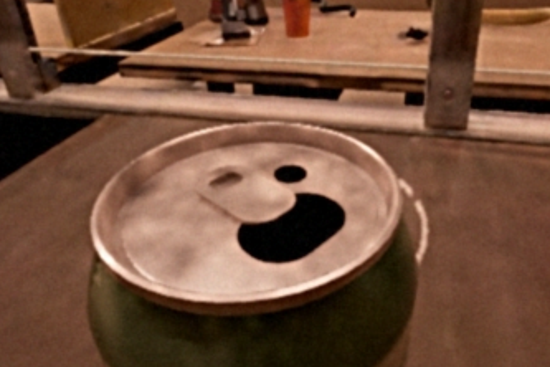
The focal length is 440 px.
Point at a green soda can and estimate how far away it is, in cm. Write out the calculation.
Pixel: (222, 227)
Endpoints: (85, 300), (415, 300)
Size in the image = 415 - 85 = 330 px
Real size ≈ 5.6 cm
Depth = focal length × real size / size in the image = 440 × 5.6 / 330 = 7.5 cm
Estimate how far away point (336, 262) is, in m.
0.07
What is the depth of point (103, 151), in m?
0.35
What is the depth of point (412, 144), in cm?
36.1
